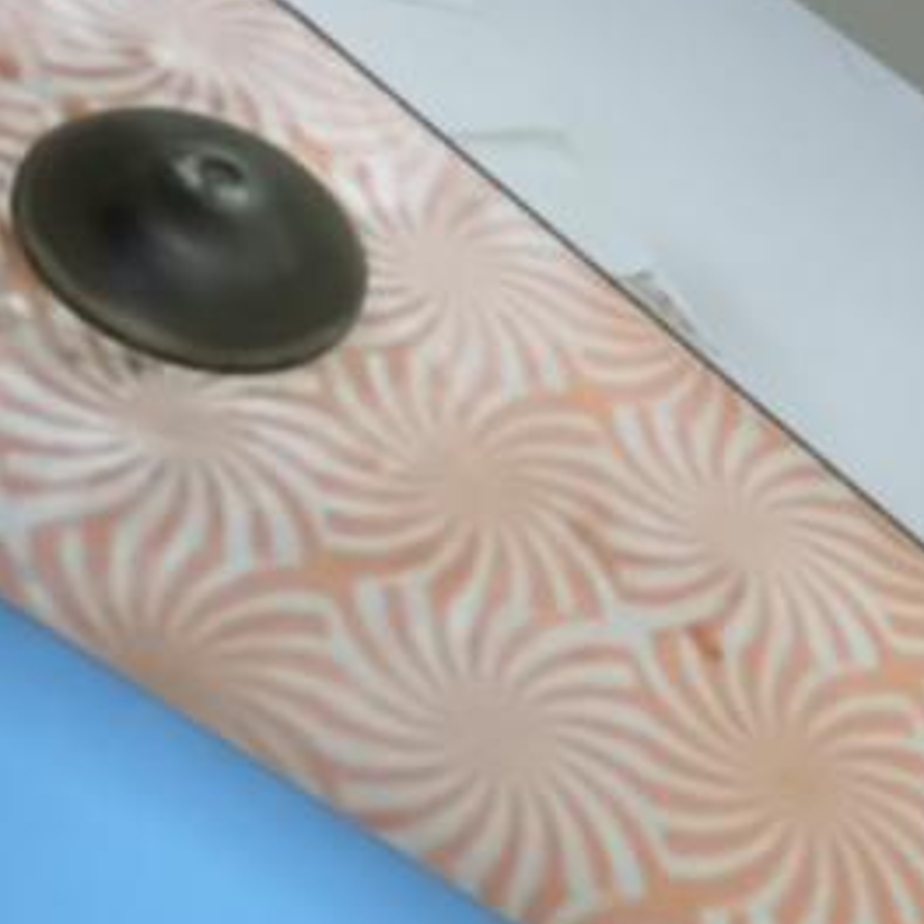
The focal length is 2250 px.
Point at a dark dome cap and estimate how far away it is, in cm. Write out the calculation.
Pixel: (253, 222)
Opposite edges: (24, 156), (355, 321)
Apparent size = √((355 - 24)² + (321 - 156)²) = 370 px
True size ≈ 3.0 cm
Distance from the camera = focal length × true size / apparent size = 2250 × 3.0 / 370 = 18.2 cm
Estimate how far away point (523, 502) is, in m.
0.18
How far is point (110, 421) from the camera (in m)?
0.17
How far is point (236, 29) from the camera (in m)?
0.21
